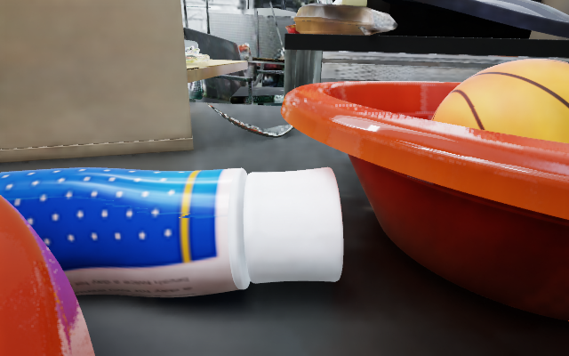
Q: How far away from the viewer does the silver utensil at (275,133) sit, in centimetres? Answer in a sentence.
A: Its depth is about 25.3 centimetres.
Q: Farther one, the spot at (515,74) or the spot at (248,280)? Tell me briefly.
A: the spot at (515,74)
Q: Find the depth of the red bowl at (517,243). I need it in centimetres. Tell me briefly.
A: Depth: 6.7 centimetres.
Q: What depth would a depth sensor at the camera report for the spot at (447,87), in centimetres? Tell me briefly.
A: About 17.1 centimetres from the camera.
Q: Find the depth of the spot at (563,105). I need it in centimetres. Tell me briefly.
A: Approximately 9.2 centimetres.
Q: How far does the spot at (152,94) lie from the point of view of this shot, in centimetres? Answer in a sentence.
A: I'd say 18.6 centimetres.
